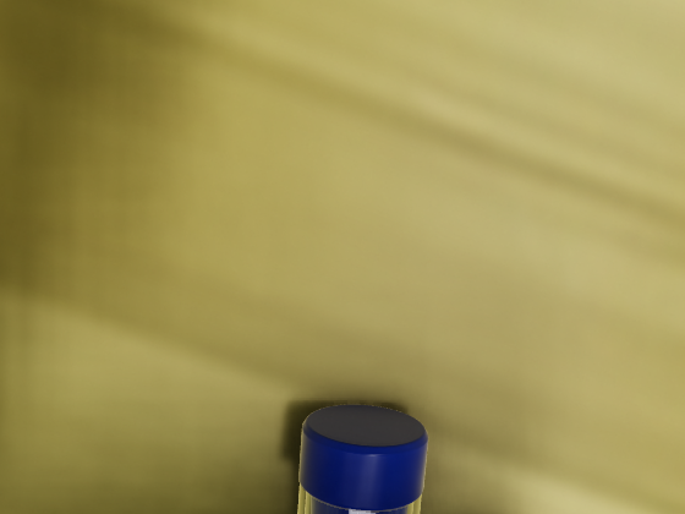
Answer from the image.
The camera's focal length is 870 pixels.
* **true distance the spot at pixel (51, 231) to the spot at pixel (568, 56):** 70 mm
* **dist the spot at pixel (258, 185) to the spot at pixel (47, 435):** 45 mm
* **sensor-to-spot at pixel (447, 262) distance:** 115 mm
